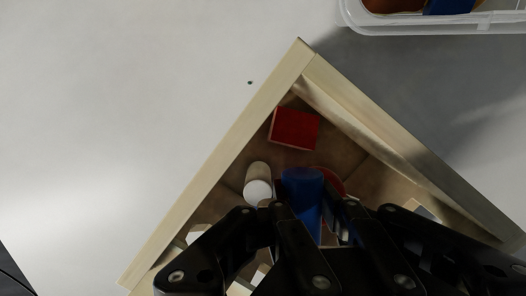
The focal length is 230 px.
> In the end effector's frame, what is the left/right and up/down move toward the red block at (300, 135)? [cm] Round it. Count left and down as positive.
(-1, -4)
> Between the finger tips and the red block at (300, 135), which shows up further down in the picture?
the finger tips
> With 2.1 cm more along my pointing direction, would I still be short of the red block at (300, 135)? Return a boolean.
true
